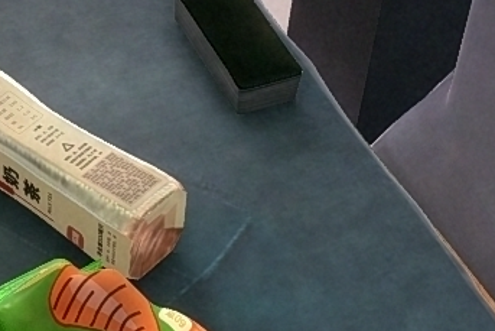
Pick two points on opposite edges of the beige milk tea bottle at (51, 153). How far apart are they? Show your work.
Real size ≈ 6.2 cm
Opposite edges: (19, 202), (72, 123)
Apparent size = √((72 - 19)² + (202 - 123)²) = 95 px
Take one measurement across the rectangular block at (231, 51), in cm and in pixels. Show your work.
Real size ≈ 5.3 cm
Opposite edges: (207, 67), (271, 26)
Apparent size = √((271 - 207)² + (67 - 26)²) = 76 px
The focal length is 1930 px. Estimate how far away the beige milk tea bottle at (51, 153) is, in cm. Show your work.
Distance = focal length × real size / apparent size = 1930 × 6.2 / 95 = 126.0 cm
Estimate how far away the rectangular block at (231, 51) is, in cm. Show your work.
Distance = focal length × real size / apparent size = 1930 × 5.3 / 76 = 134.6 cm
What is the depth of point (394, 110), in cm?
174.7
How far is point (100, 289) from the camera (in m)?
1.160
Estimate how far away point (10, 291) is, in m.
1.186
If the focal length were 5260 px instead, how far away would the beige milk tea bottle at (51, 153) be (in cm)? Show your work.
Distance = focal length × real size / apparent size = 5260 × 6.2 / 95 = 343.3 cm
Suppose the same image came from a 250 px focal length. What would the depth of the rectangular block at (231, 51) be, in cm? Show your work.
Distance = focal length × real size / apparent size = 250 × 5.3 / 76 = 17.4 cm
